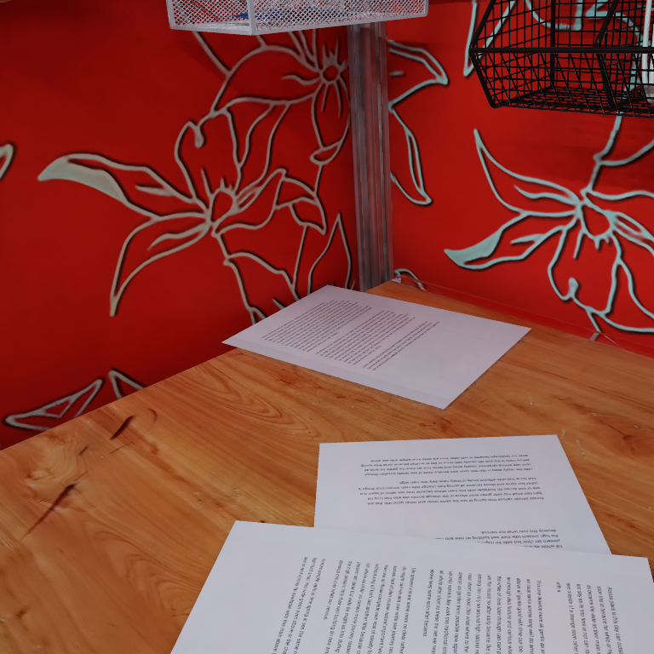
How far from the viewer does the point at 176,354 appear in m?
0.877

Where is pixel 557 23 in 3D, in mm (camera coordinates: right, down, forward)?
(238, -313, 755)

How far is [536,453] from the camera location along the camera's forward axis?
0.623 metres

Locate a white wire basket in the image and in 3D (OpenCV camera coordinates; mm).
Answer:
(254,23), at (-64, -266, 641)

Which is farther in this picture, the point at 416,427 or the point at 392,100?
the point at 392,100

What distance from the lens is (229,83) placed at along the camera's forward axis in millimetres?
826

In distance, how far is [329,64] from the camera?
91.8 centimetres

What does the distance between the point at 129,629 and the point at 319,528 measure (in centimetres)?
15.0

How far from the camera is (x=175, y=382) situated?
0.787 m

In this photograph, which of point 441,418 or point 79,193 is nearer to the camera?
point 441,418

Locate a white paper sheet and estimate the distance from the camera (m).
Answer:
(537, 490), 0.578 m

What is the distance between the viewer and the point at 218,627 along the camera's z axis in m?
0.470

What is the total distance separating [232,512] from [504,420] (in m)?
0.266

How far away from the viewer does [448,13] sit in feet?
2.769

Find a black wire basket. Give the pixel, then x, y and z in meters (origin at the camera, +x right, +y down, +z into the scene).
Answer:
[622, 48], at (0.217, -0.205, 0.537)

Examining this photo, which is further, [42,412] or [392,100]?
[392,100]

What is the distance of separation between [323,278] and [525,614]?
0.616m

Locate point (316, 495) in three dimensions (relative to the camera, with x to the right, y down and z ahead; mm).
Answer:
(-9, 136, 590)

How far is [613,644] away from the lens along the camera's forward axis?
17.24 inches

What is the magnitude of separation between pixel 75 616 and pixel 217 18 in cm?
58.0
